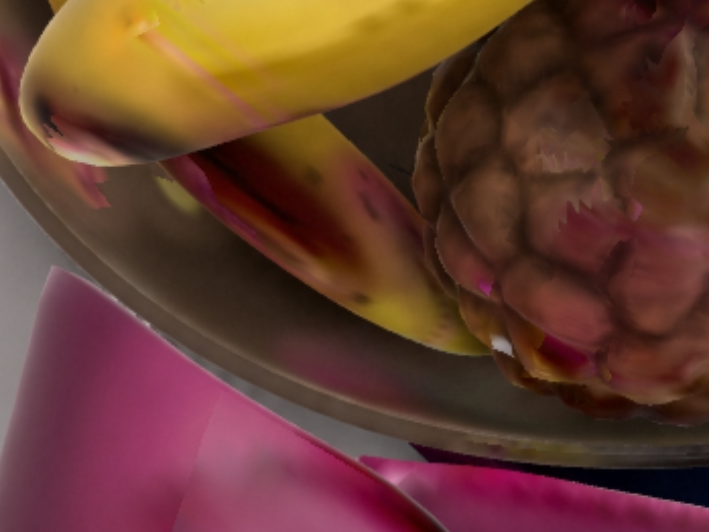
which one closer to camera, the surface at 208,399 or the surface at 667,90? The surface at 208,399
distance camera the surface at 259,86 25.8 centimeters
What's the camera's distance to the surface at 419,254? 30.9 centimeters
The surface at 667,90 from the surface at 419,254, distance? 7.2 centimeters
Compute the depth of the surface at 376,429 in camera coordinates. 28.7 centimeters
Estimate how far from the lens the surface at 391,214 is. 31.0 centimeters
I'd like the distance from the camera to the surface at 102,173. 34.5 centimeters
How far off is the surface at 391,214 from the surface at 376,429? 4.7 centimeters
